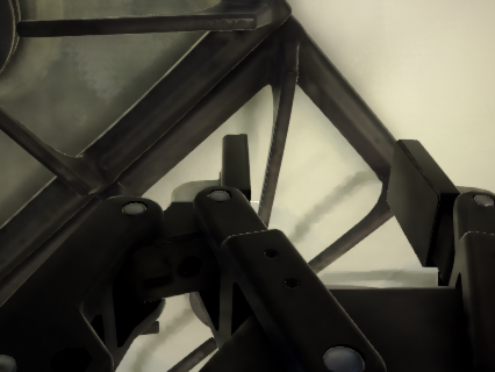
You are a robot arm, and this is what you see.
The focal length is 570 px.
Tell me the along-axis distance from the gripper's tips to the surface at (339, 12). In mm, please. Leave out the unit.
132
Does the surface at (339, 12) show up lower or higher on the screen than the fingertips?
higher
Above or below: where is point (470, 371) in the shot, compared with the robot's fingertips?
below
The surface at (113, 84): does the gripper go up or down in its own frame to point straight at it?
down
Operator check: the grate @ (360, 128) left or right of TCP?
right
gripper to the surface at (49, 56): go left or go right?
left
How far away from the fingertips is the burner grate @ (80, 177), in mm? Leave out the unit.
147
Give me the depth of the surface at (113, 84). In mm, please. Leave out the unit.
318
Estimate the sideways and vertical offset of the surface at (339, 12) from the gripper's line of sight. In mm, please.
right by 29 and up by 19
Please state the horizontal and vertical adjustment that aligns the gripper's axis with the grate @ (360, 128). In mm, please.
right by 44 and down by 41
